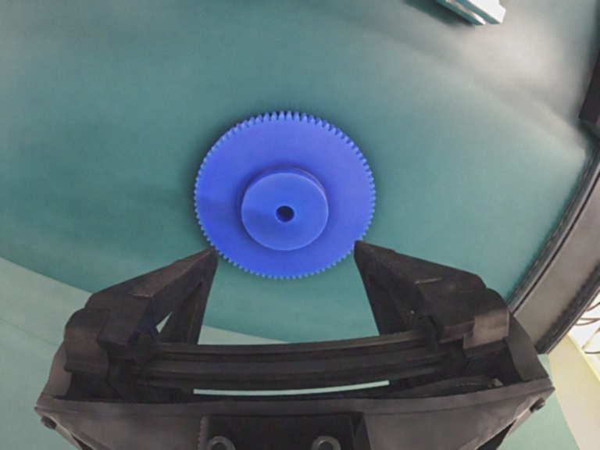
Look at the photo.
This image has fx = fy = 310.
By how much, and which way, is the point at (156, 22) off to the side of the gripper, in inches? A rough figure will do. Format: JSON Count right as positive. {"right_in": -3}
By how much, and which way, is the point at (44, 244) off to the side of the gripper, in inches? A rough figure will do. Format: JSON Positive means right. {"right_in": -9}
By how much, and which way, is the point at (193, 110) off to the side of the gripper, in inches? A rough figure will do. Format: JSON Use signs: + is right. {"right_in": -2}
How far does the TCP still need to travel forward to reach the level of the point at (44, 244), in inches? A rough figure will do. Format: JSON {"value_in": 3}
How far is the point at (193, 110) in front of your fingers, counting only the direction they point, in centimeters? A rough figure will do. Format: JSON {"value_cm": 7}
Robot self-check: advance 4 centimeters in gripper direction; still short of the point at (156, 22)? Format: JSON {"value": true}
